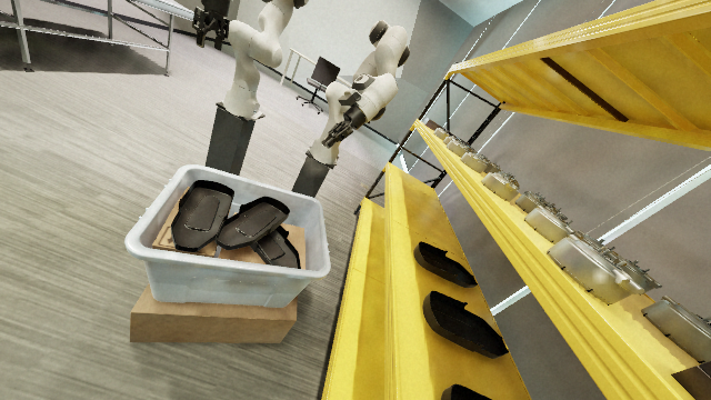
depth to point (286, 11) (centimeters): 104.4
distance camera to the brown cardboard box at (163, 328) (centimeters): 76.8
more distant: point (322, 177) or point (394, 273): point (322, 177)
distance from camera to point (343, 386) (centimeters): 80.3
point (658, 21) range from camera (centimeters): 36.0
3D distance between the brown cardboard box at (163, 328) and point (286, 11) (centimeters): 141.8
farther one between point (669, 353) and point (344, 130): point (344, 130)
